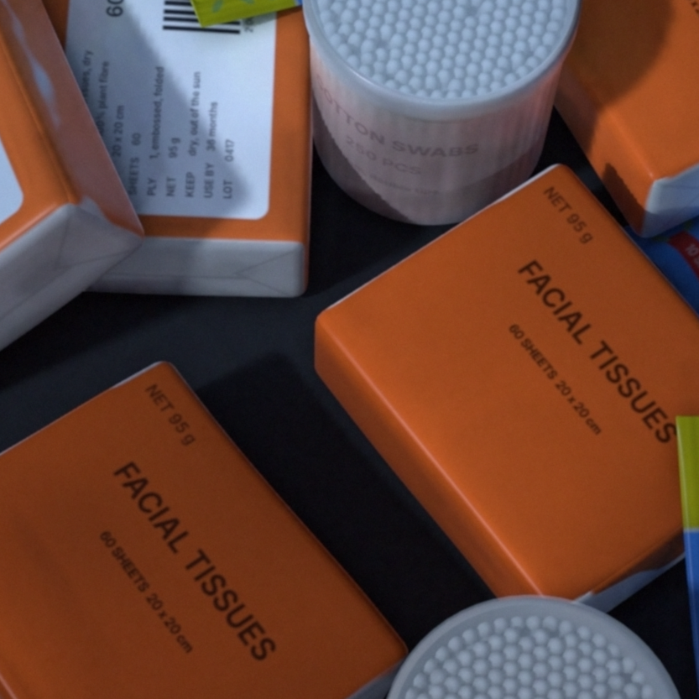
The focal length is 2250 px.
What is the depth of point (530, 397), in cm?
61.9
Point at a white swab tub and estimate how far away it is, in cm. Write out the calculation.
Pixel: (371, 6)
Edge pixels: (303, 15), (579, 15)
Apparent span = 579 - 303 = 276 px
Real span ≈ 7.6 cm
Depth = focal length · real span / apparent span = 2250 · 7.6 / 276 = 62.0 cm
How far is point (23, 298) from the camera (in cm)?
60.9
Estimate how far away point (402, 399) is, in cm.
61.7
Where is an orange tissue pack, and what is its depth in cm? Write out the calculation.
Pixel: (583, 371)
Edge pixels: (426, 245), (682, 558)
Apparent span = √((682 - 426)² + (558 - 245)²) = 404 px
Real span ≈ 11.3 cm
Depth = focal length · real span / apparent span = 2250 · 11.3 / 404 = 62.9 cm
